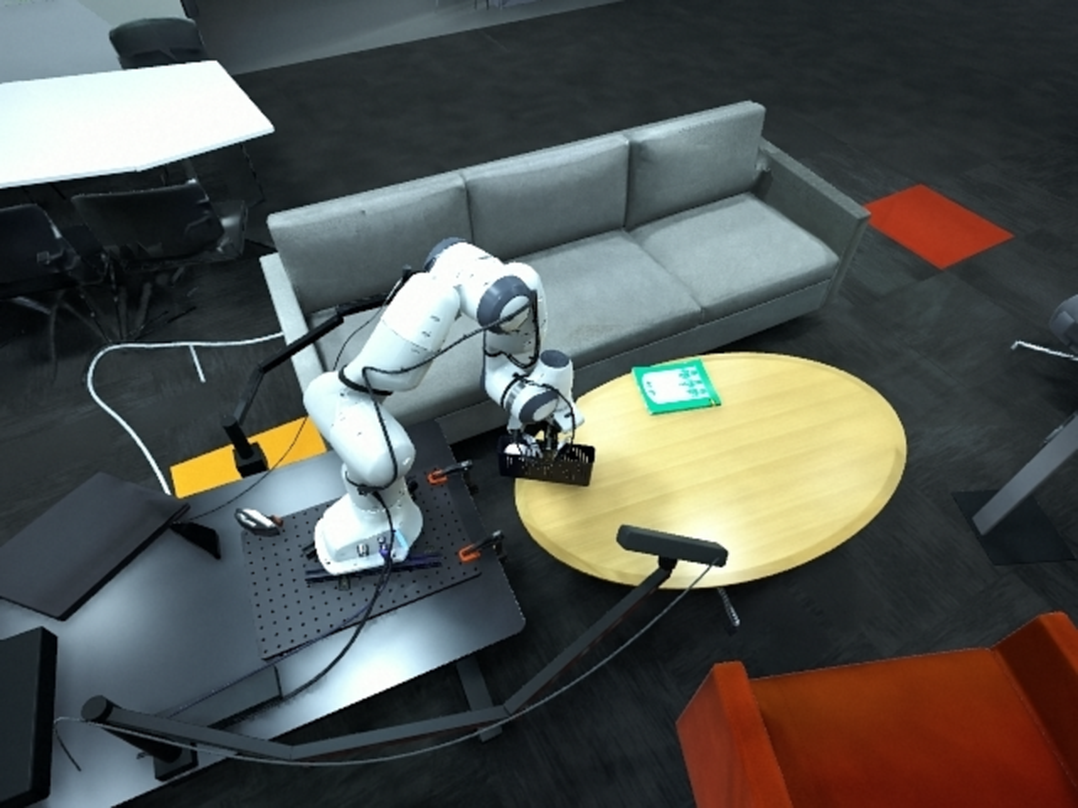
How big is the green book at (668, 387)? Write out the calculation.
Real size ≈ 23.0 cm
Endpoints: (640, 392), (710, 381)
Apparent size = sqrt((710 - 640)^2 + (392 - 381)^2) = 71 px
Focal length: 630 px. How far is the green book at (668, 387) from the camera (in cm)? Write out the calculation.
Distance = focal length * real size / apparent size = 630 * 23.0 / 71 = 204.1 cm
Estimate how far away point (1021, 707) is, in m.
1.477
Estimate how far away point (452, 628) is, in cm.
126.6
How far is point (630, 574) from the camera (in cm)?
156.2
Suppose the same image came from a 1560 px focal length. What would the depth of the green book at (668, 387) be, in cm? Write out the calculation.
Distance = focal length * real size / apparent size = 1560 * 23.0 / 71 = 505.4 cm
